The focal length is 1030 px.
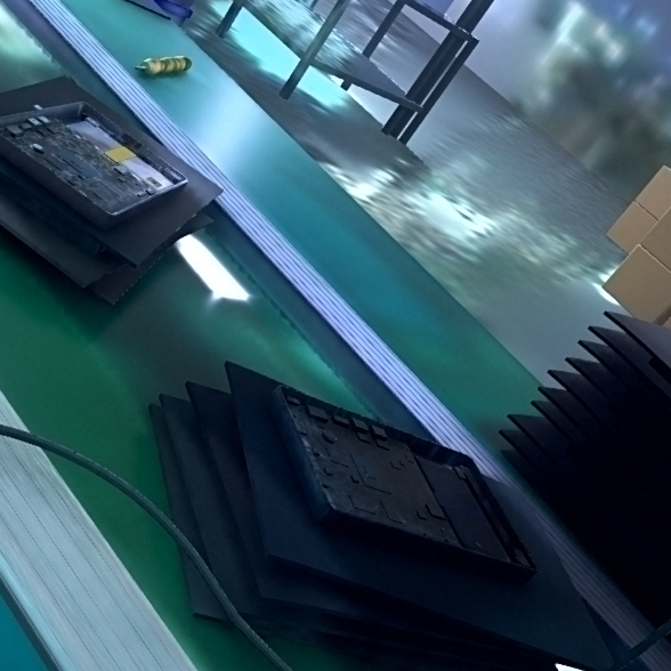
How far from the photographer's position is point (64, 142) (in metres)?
0.994

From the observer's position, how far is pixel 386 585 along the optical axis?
2.219 ft

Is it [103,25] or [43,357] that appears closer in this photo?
[43,357]

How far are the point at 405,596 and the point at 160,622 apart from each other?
18.2 cm

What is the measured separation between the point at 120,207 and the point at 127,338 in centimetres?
13.7

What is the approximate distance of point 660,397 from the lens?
1.065 metres

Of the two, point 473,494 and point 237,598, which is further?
point 473,494

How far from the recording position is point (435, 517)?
77.5 centimetres

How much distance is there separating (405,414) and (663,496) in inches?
10.64

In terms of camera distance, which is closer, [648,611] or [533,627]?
[533,627]

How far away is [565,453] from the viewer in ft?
3.611

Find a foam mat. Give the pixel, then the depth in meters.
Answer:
[482,601], 0.736 meters

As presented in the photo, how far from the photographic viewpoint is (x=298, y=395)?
2.598ft

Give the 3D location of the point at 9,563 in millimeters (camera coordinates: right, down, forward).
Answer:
(-174, 121, 540)

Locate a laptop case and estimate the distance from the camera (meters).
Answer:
[353,498], 0.721 meters

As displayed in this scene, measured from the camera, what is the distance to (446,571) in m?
0.741

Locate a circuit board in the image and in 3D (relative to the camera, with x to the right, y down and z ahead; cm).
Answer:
(91, 163), at (-23.1, -16.2, 99.1)

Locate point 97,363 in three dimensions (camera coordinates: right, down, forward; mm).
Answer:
(-190, 22, 821)

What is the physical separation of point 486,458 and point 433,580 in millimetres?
367

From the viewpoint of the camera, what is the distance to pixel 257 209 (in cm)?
127.2
